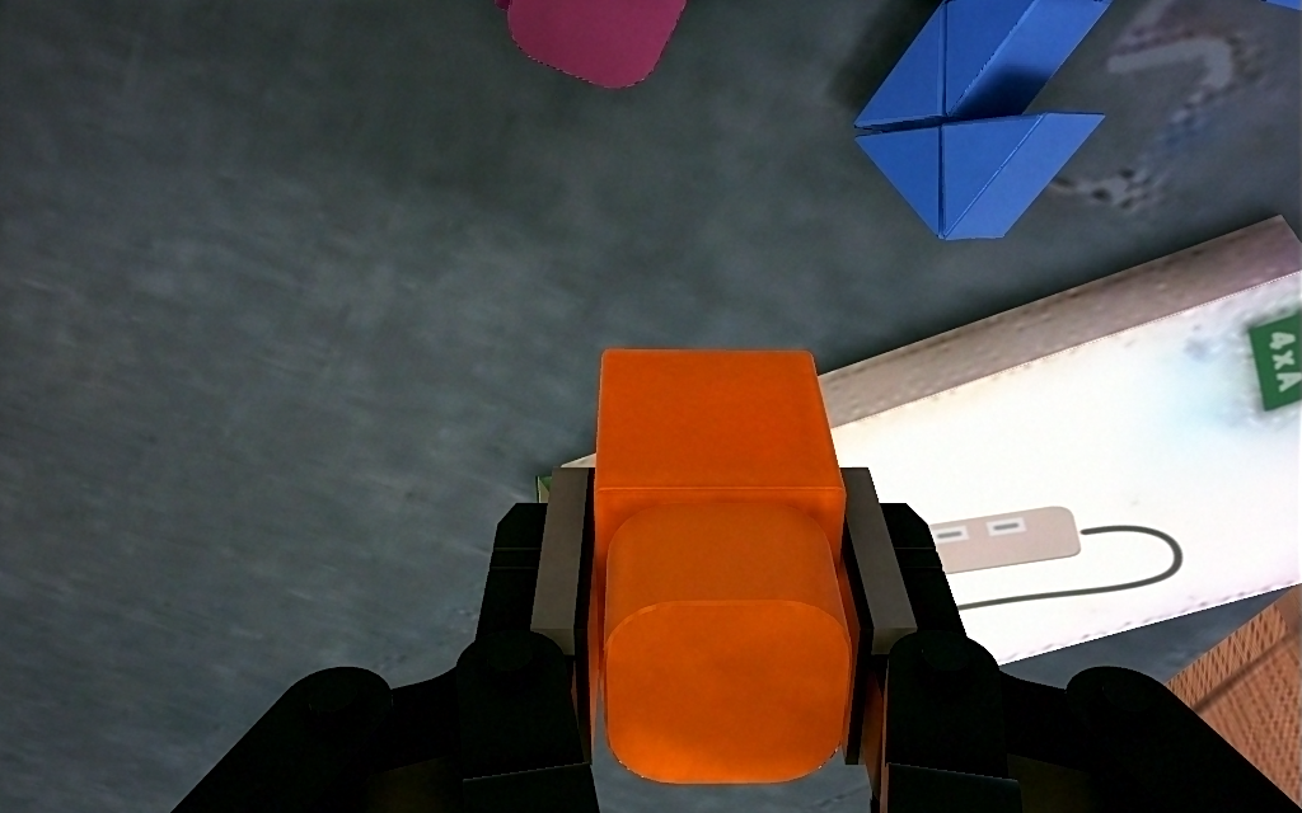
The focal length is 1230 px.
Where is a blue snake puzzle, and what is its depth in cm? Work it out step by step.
Position in the image: (970, 64)
Edges: (921, 30), (1070, 157)
Size in pixels = √((1070 − 921)² + (157 − 30)²) = 196 px
Physical size ≈ 3.9 cm
Distance = focal length × physical size / size in pixels = 1230 × 3.9 / 196 = 24.5 cm
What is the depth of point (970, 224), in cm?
24.7
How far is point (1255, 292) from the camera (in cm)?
27.9
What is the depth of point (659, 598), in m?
0.14
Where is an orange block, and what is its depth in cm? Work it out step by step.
Position in the image: (673, 450)
Edges: (596, 568), (840, 561)
Size in pixels = √((840 − 596)² + (568 − 561)²) = 244 px
Physical size ≈ 3.1 cm
Distance = focal length × physical size / size in pixels = 1230 × 3.1 / 244 = 15.6 cm
